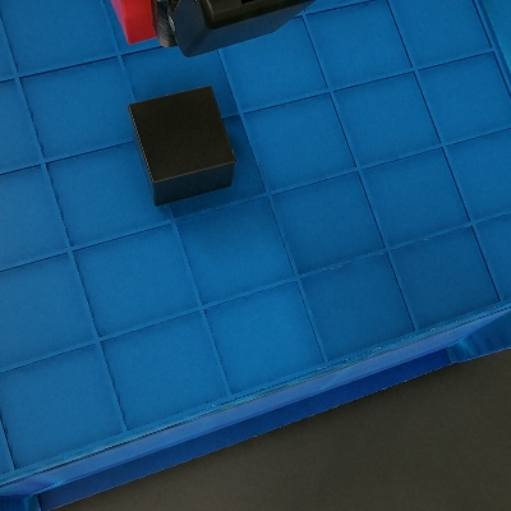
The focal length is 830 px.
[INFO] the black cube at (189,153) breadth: 0.036 metres
